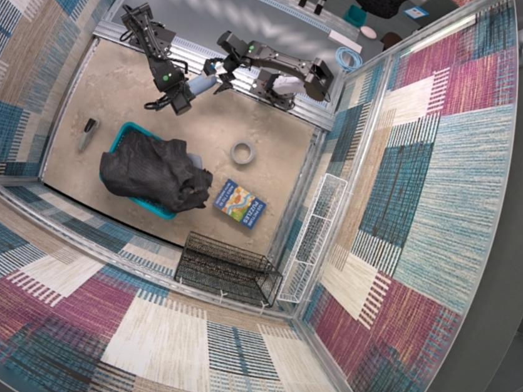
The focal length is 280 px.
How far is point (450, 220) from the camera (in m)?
0.47
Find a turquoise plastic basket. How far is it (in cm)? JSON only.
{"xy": [126, 126], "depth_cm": 94.3}
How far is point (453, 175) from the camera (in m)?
0.50
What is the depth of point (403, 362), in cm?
40.7
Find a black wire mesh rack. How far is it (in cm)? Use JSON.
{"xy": [270, 306], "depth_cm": 80.9}
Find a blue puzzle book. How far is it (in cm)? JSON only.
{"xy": [234, 197], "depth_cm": 113.1}
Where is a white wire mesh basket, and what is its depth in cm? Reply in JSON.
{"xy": [324, 175], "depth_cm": 88.8}
